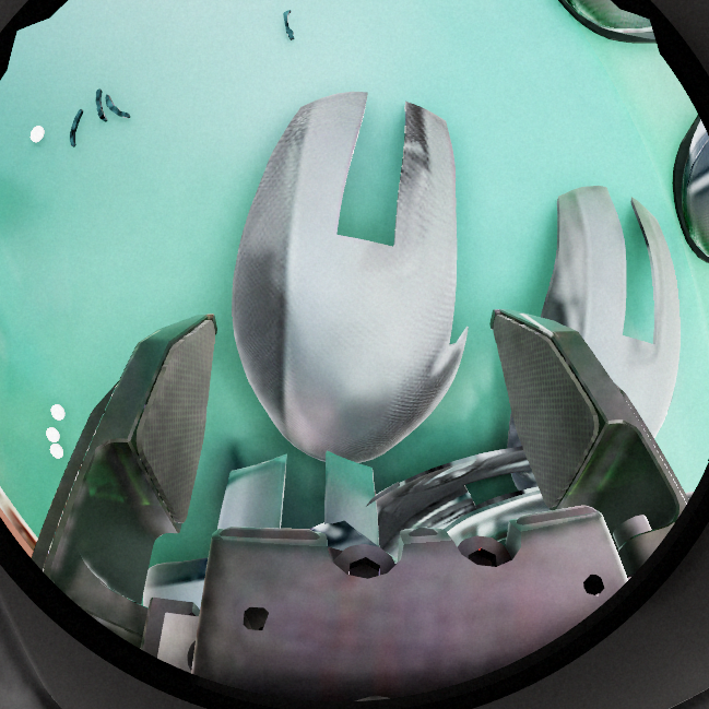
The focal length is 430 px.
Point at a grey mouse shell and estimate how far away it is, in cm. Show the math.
Position in the image: (322, 294)
Edges: (232, 287), (456, 269)
Apparent span = sqrt((456 - 232)**2 + (287 - 269)**2) = 225 px
Physical span ~ 5.8 cm
Depth = focal length * physical span / apparent span = 430 * 5.8 / 225 = 11.1 cm
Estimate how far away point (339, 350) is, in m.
0.106
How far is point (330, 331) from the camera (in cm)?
10.5
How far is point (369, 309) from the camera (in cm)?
10.3
